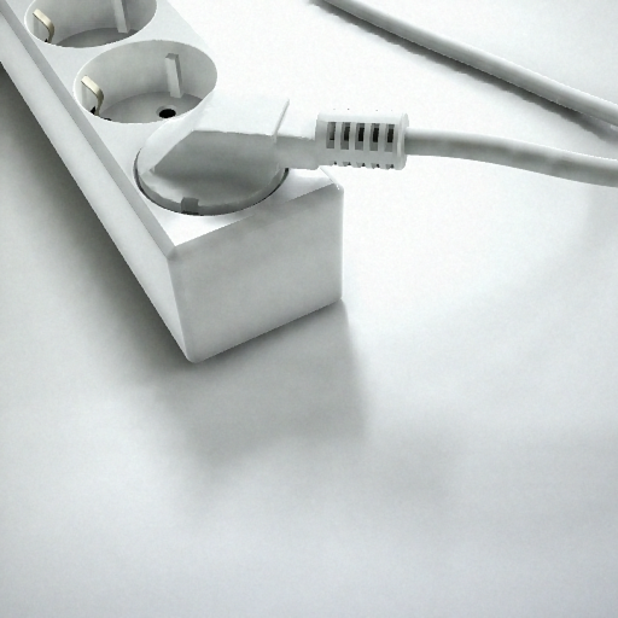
[request] Give me the depth of the kettle power cord at (429, 145). Answer in cm. Leave out the unit.
[reply] 22.0
[request] How far away from the viewer does the point at (357, 110) sit? Answer in cm. Leave out the unit.
[reply] 22.3
[request] What depth would a depth sensor at the camera report for the point at (468, 249)? Answer in cm. Leave out the unit.
[reply] 27.8
[request] Guess how far the point at (509, 587) is from the lens. Answer in cm. Leave out the unit.
[reply] 20.8
[request] Is the point at (522, 18) less than 30 cm from the camera?
[reply] no
